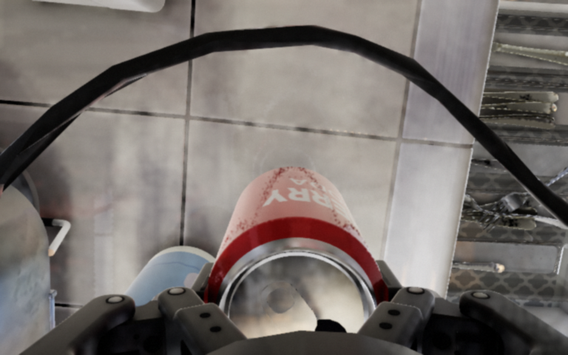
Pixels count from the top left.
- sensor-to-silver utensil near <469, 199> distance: 54.7 centimeters.
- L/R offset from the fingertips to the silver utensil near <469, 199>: Right 21.6 centimeters.
